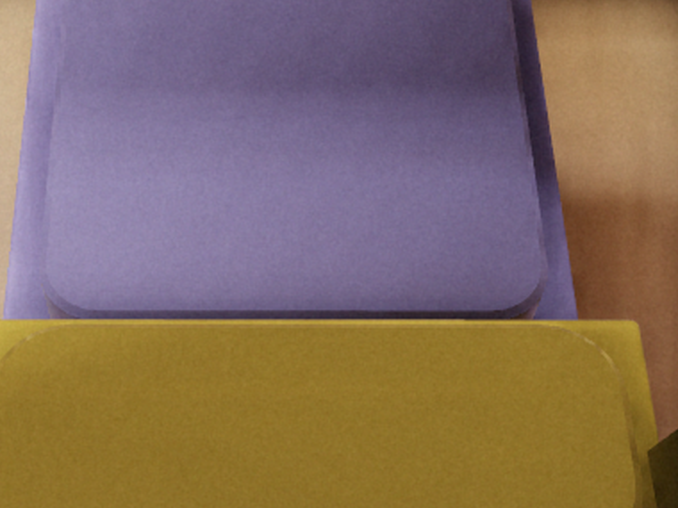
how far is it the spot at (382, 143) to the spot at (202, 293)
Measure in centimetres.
Approx. 1.4 centimetres.
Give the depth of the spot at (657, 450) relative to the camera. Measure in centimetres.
Approx. 5.8 centimetres.
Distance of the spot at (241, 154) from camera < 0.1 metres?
Yes.
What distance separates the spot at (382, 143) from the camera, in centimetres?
Approx. 7.3 centimetres.
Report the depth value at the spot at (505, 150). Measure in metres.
Approx. 0.074 metres.
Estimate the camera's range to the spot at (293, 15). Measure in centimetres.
Approx. 7.8 centimetres.
